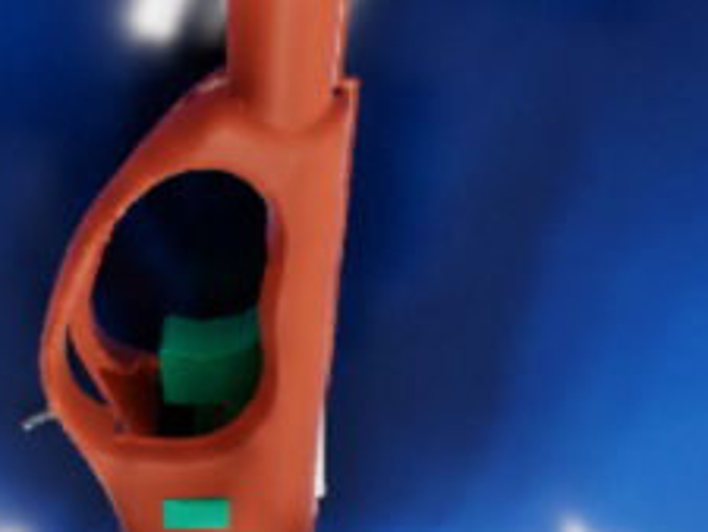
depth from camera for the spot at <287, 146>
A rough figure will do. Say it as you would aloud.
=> nine centimetres
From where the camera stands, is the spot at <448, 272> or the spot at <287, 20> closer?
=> the spot at <287, 20>
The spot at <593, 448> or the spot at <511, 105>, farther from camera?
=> the spot at <593, 448>
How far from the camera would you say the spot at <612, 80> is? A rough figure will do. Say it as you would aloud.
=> eleven centimetres
